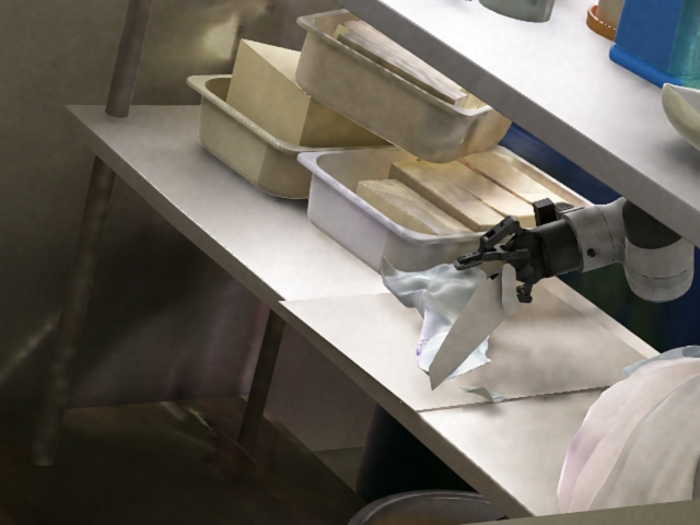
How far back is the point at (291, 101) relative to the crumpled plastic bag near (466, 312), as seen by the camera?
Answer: With the crumpled plastic bag near (466, 312) set to zero depth, the point at (291, 101) sits at 0.56 m.
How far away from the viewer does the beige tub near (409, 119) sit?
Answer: From the lens, the beige tub near (409, 119) is about 3.48 m away.
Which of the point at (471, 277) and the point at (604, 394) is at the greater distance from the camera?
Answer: Comparing how far the point at (471, 277) and the point at (604, 394) are from the camera, the farther is the point at (471, 277).
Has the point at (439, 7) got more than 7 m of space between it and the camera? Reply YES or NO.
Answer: NO
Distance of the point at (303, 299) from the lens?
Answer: The z-distance from the camera to the point at (303, 299) is 3.27 m.
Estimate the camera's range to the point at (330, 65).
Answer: From where the picture was taken, the point at (330, 65) is about 3.51 m away.
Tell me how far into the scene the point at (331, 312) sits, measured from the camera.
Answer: From the lens, the point at (331, 312) is about 3.24 m away.
